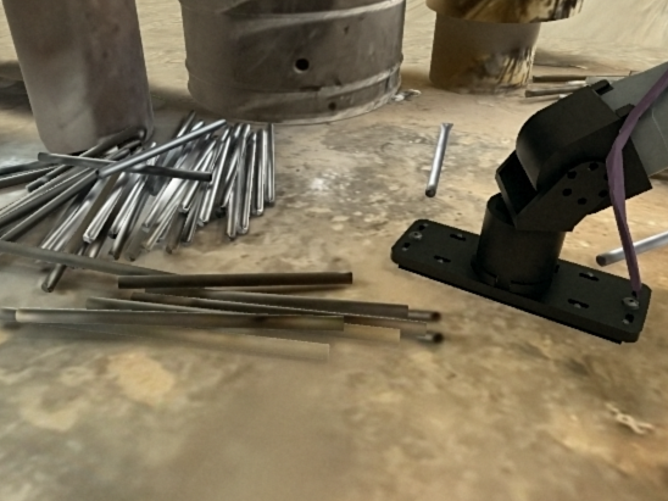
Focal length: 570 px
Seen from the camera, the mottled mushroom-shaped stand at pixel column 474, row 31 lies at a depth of 853 mm.
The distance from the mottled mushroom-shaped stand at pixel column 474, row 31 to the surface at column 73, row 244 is 639 mm.
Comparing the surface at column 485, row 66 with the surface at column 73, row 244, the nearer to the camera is the surface at column 73, row 244.
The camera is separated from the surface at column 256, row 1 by 713 mm.
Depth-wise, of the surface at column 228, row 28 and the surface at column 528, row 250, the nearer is the surface at column 528, row 250.
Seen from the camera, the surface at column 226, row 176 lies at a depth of 628 mm.
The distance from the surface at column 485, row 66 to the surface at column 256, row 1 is 362 mm.
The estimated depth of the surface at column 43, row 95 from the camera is 654 mm.
